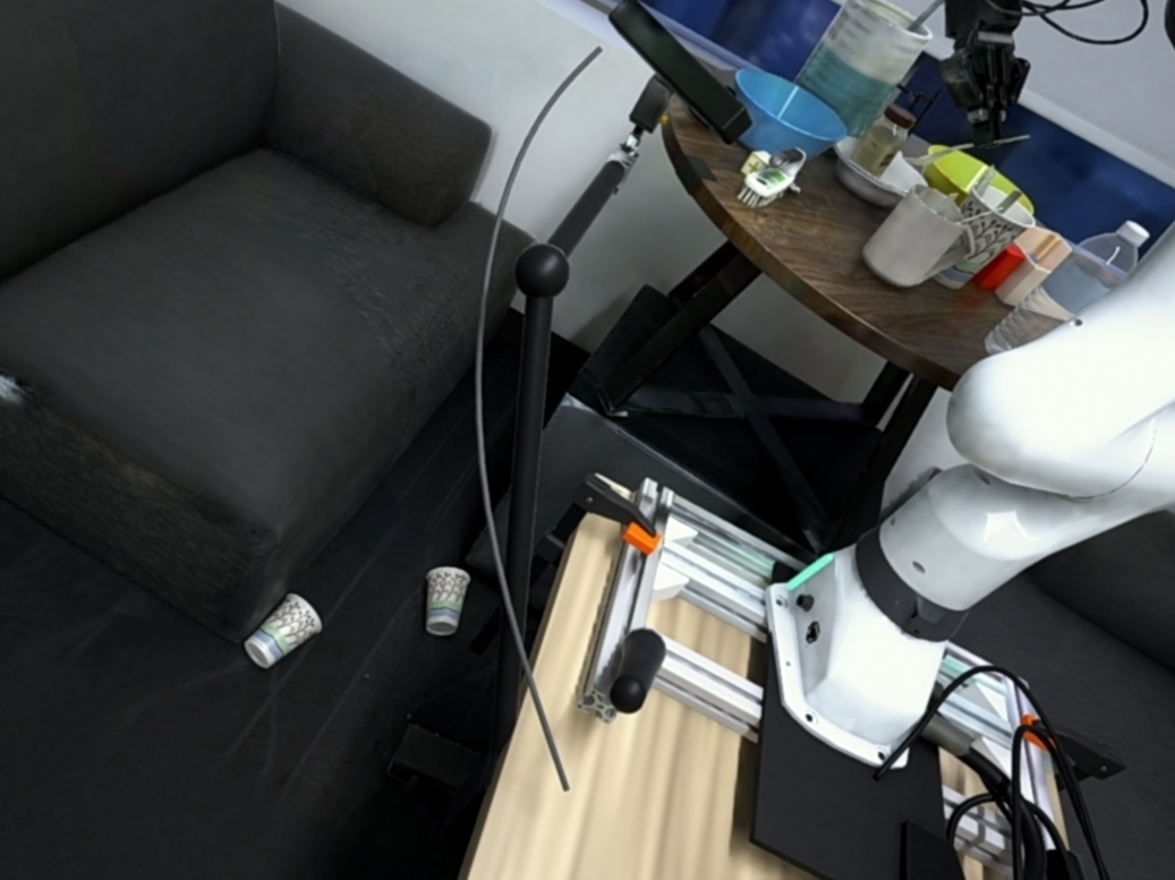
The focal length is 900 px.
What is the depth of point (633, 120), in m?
0.858
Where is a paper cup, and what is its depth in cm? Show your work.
Location: (446, 605)
Edge pixels: (448, 567), (448, 635)
Apparent span = 635 - 567 = 68 px
Real span ~ 13.2 cm
Distance = focal length * real span / apparent span = 900 * 13.2 / 68 = 174.7 cm
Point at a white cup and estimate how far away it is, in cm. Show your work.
Location: (917, 239)
Edge pixels: (890, 283), (955, 203)
Apparent span = sqrt((955 - 890)**2 + (283 - 203)**2) = 103 px
Real span ~ 12.2 cm
Distance = focal length * real span / apparent span = 900 * 12.2 / 103 = 106.6 cm
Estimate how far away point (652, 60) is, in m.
0.831
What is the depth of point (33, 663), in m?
1.461
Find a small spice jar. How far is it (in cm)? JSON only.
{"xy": [878, 151], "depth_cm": 127.2}
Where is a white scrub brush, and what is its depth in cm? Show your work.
Location: (760, 186)
Edge pixels: (744, 201), (804, 153)
Apparent span = sqrt((804 - 744)**2 + (201 - 153)**2) = 77 px
Real span ~ 10.1 cm
Distance = focal length * real span / apparent span = 900 * 10.1 / 77 = 118.1 cm
